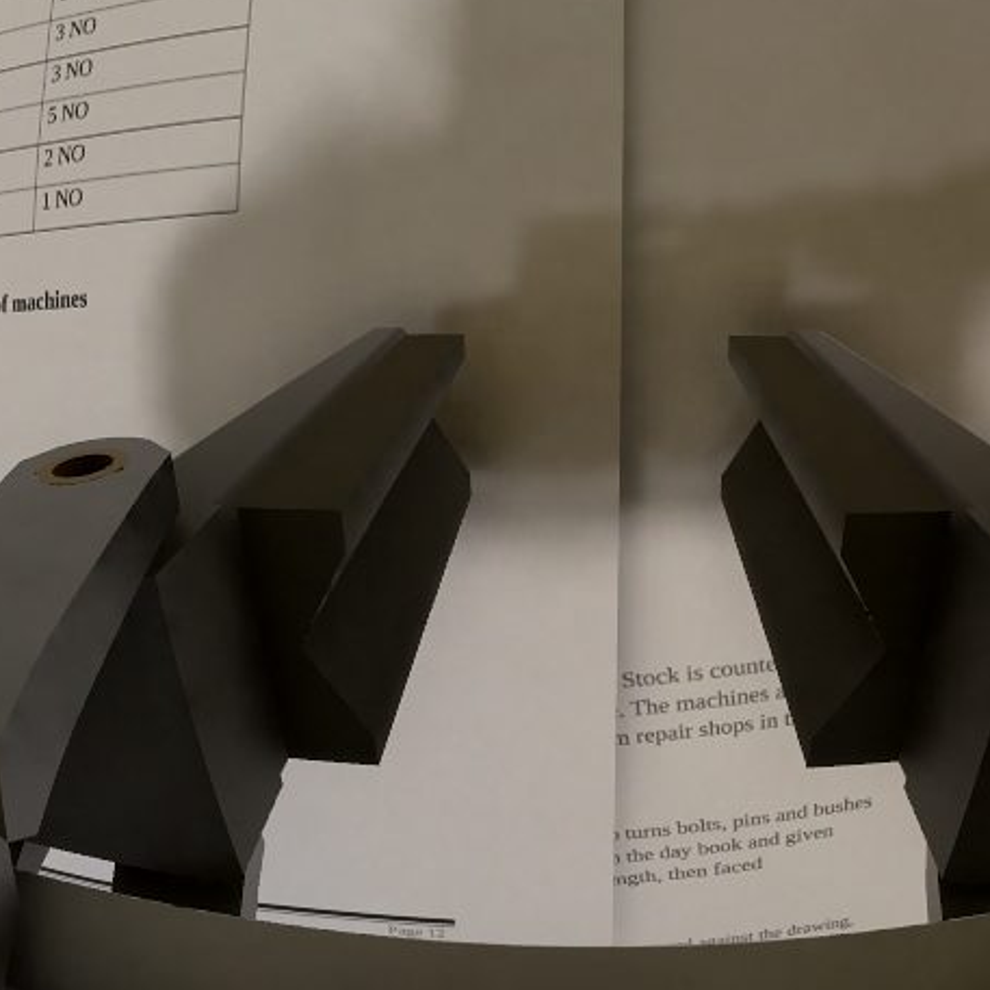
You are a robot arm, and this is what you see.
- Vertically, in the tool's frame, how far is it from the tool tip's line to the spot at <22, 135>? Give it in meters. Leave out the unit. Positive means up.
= 0.043
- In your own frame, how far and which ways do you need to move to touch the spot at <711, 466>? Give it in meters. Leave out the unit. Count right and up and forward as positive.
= 0.017, -0.012, 0.013
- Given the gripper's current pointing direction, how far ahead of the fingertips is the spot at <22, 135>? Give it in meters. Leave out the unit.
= 0.019
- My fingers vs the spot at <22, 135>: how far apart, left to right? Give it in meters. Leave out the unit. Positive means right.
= -0.093
